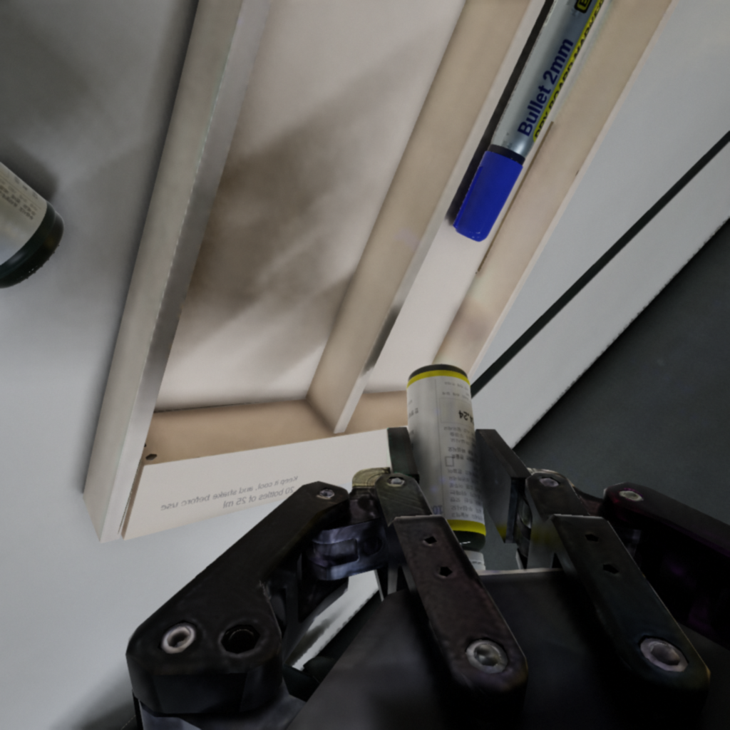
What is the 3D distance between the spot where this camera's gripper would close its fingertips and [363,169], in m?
0.109

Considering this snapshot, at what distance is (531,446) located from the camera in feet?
1.584

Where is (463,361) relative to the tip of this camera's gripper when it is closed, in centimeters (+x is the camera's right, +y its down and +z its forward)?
(2.9, -3.4, 9.6)

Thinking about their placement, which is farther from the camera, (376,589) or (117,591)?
(376,589)

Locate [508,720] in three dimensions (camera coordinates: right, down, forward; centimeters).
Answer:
(1.9, 4.7, 6.1)

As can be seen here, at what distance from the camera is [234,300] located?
16.6 centimetres

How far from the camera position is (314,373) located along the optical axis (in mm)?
215

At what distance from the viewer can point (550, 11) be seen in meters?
0.183

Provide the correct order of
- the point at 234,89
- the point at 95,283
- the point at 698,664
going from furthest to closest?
1. the point at 95,283
2. the point at 234,89
3. the point at 698,664

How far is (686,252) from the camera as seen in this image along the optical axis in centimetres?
51.9

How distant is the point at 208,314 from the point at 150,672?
0.116 m

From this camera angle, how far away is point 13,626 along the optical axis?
0.181 metres

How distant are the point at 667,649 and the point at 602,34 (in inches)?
9.97

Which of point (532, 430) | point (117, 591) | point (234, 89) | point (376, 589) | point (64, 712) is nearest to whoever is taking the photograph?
point (234, 89)

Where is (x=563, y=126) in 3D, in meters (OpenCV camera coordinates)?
(0.097, -0.117, 0.225)

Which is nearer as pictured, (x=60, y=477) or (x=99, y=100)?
(x=99, y=100)

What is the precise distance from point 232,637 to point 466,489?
0.304 feet

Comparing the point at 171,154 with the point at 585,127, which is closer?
the point at 171,154

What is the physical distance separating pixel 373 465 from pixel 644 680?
0.186 m

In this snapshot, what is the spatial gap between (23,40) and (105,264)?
53mm

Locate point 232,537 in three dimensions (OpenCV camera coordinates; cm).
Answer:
(-7.1, 9.2, 24.4)

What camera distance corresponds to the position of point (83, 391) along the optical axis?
14.9cm

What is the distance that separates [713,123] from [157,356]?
46.5 centimetres

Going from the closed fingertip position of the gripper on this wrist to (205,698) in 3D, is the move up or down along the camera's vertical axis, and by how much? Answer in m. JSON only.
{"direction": "down", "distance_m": 0.017}

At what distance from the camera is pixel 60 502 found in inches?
6.52

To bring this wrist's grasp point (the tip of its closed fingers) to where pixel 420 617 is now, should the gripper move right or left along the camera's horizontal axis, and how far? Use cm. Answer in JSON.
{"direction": "left", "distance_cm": 1.8}

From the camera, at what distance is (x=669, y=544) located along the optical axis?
11.1cm
